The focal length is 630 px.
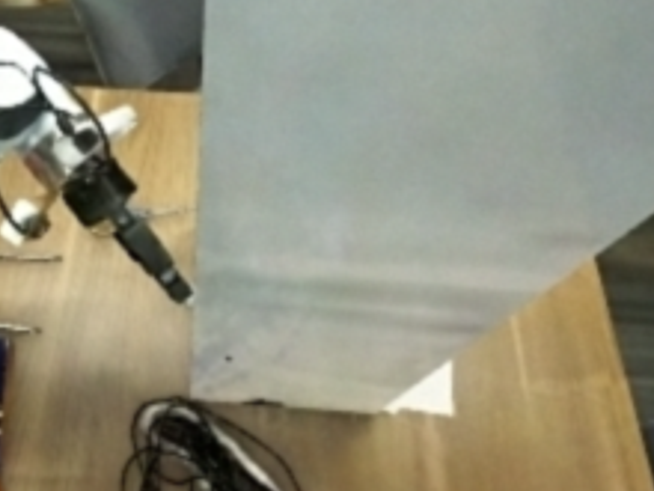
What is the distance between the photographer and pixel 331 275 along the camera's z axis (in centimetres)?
54.3

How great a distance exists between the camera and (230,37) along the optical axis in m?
0.287

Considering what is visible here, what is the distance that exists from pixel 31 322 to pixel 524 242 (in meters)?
0.806

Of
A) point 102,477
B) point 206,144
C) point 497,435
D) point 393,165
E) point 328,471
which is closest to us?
point 206,144

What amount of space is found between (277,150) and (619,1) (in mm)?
176

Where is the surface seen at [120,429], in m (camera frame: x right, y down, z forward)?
(-0.321, 0.286, 0.942)

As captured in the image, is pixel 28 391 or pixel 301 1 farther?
pixel 28 391

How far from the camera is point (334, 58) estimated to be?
1.002 ft

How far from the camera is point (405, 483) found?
39.64 inches

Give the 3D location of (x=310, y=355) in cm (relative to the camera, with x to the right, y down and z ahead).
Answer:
(-2.4, 12.8, 75.8)

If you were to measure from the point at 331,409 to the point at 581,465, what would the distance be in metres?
0.380

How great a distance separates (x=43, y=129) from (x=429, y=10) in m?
0.456

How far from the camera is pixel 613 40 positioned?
0.309 m

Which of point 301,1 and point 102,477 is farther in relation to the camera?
point 102,477

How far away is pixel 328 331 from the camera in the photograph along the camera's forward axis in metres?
0.678

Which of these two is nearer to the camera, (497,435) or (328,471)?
(328,471)

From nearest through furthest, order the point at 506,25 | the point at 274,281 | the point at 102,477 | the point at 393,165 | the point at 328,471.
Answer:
1. the point at 506,25
2. the point at 393,165
3. the point at 274,281
4. the point at 102,477
5. the point at 328,471

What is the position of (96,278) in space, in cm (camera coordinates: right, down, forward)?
(-39.9, 5.7, 103.6)

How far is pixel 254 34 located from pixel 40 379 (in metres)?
0.844

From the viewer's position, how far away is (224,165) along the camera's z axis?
385 mm

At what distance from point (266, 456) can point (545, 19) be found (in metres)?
0.822

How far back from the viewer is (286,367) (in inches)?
31.77

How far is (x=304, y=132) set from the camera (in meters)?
0.358
